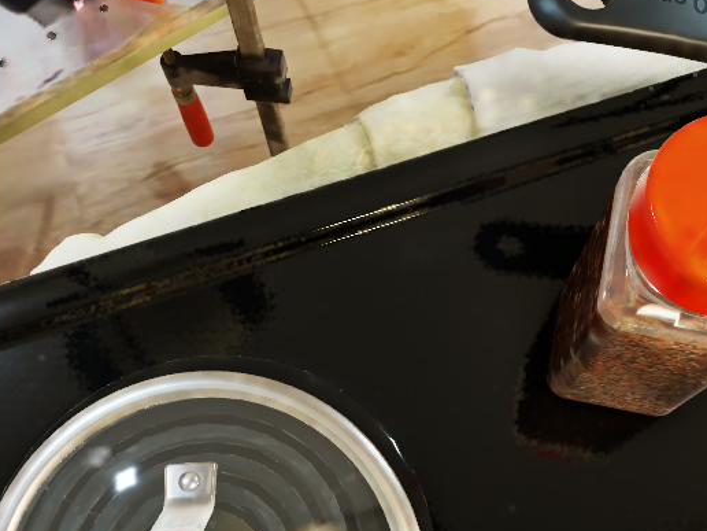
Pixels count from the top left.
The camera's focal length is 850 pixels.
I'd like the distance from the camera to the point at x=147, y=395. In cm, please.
34.8 cm
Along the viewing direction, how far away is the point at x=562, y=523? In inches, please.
13.4 in
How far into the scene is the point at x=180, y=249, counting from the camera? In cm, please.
39.1 cm
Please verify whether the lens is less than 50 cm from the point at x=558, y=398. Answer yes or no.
yes
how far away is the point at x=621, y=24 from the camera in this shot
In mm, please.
295 mm
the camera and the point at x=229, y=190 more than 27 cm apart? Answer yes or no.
yes
